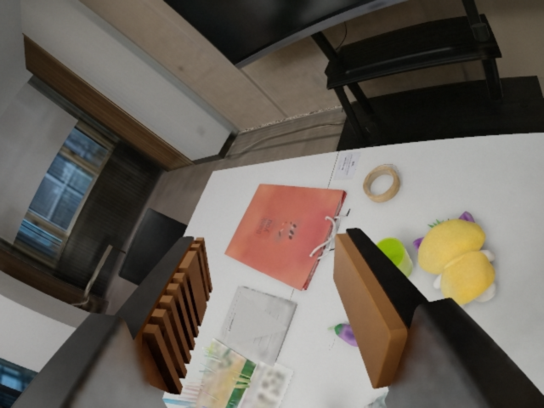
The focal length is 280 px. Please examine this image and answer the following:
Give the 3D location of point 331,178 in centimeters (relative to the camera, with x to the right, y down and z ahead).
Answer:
(18.3, -8.0, 84.0)

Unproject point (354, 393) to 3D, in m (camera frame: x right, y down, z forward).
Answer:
(0.174, 0.401, 0.473)

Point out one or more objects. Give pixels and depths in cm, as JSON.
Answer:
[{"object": "grey booklet", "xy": [263, 325], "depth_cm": 71.4}, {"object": "tan ring", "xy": [371, 176], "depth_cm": 71.3}, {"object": "yellow plush toy", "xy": [461, 263], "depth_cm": 39.5}, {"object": "coral-red paper bag", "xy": [293, 214], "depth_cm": 84.4}]

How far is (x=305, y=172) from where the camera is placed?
931 millimetres

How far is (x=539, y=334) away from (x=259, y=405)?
0.66 metres

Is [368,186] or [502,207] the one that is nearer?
[502,207]

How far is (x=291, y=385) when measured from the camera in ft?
1.88

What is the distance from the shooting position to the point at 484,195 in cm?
48.9

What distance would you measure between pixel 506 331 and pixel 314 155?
77.7 cm

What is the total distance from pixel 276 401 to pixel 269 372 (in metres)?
0.08

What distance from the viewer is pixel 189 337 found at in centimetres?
5.0

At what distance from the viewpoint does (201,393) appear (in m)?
0.71

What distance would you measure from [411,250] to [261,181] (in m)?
0.66

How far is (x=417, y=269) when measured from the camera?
1.739ft

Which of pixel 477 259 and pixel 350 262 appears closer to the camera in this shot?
pixel 350 262

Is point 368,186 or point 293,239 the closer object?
point 368,186

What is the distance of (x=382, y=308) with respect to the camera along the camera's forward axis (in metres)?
0.04

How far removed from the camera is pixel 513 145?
0.47 m
